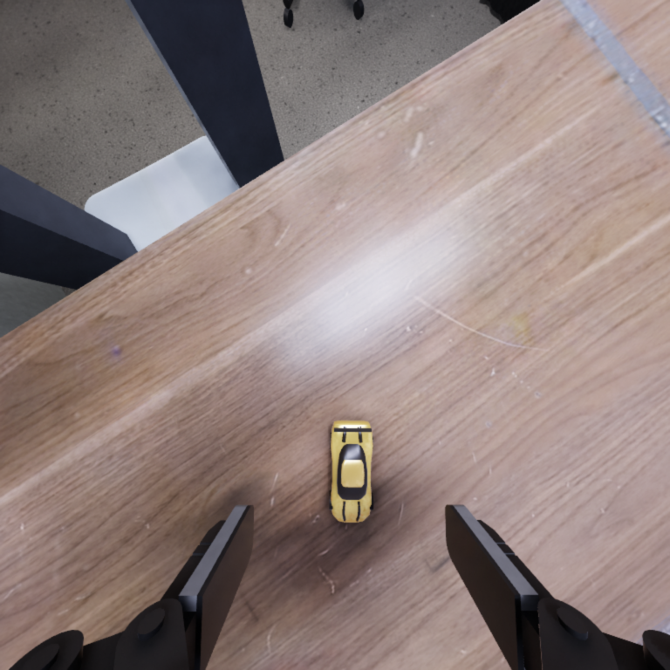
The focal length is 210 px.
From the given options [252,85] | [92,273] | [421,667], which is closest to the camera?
[421,667]

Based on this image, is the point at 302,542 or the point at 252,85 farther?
the point at 252,85

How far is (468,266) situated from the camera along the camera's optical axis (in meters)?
0.17

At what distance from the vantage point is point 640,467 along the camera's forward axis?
0.16 metres

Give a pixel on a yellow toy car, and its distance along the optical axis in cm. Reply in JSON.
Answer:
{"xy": [354, 435], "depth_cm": 15.0}

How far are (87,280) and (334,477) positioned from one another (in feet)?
2.59

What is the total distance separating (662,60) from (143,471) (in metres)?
0.55

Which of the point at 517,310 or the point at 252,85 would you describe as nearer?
the point at 517,310

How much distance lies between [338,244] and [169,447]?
0.672ft

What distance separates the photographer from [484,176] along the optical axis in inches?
7.01

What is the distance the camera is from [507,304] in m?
0.17

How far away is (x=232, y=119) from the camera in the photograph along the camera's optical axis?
16.93 inches

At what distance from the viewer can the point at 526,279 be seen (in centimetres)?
17.3

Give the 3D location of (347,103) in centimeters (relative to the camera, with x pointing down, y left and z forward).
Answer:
(-119.1, -6.5, 110.1)

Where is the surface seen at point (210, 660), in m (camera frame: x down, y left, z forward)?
(0.235, 0.090, 0.154)

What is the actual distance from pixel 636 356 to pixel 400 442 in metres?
0.20

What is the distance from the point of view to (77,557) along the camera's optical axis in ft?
0.52

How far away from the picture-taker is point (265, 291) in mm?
171
